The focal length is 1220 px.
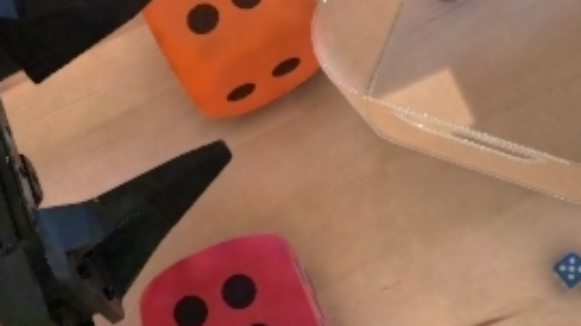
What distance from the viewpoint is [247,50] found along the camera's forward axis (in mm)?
610

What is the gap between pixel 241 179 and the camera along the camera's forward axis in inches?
26.53

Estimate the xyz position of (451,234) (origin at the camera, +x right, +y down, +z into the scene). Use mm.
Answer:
(83, 38, 645)

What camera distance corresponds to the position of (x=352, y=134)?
2.197 ft

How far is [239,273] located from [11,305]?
0.172 metres

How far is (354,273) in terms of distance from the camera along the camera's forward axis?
0.648m

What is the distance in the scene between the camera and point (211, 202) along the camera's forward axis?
26.50 inches

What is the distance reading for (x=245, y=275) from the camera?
573 mm

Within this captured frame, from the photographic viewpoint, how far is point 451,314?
63.3 centimetres

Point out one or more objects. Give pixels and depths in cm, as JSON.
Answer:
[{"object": "big red die", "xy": [254, 307], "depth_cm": 56.8}]

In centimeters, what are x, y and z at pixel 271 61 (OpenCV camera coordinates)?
(-1.0, -5.3, 63.1)

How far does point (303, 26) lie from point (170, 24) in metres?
0.067

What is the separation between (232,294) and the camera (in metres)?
0.571
